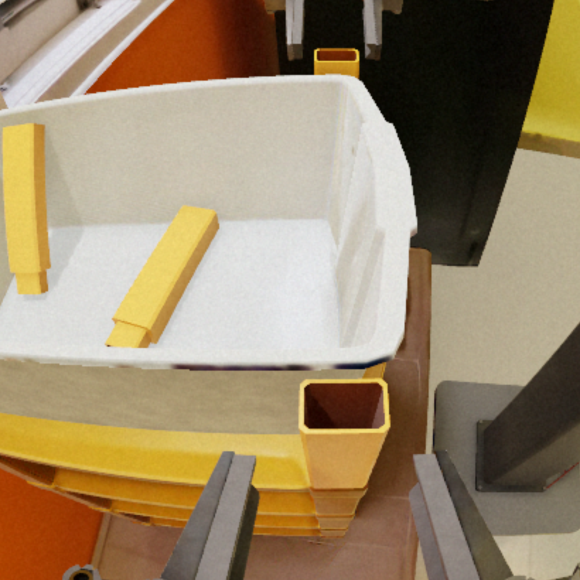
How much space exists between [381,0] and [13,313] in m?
0.418

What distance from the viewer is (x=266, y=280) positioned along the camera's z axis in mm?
363

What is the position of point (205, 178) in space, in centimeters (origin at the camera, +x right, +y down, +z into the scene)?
(-7.1, -9.1, 37.7)

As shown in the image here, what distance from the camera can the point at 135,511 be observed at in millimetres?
536

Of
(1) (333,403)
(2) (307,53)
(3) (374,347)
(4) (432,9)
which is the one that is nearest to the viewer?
(3) (374,347)

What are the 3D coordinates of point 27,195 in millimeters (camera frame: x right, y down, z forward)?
(-215, -73, 336)

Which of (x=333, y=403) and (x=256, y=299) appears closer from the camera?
(x=333, y=403)

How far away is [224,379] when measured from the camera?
20.1 cm

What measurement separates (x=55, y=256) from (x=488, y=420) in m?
1.104

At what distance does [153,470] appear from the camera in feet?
0.915

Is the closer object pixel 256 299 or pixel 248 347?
pixel 248 347

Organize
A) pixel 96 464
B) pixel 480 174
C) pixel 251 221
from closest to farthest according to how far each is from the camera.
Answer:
pixel 96 464, pixel 251 221, pixel 480 174

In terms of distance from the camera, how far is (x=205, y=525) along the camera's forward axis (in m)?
0.117

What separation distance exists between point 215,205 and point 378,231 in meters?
0.213

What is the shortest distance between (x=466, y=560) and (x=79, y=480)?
1.407 ft

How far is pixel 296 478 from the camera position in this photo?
0.891 ft

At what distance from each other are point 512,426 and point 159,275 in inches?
33.70

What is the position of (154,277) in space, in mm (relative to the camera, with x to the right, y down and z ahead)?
(-101, -8, 341)

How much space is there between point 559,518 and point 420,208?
0.937m

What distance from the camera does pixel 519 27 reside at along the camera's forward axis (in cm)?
78.0

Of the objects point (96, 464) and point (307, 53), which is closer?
point (96, 464)

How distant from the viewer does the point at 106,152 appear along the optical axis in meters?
0.360

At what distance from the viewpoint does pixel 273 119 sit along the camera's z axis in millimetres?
337
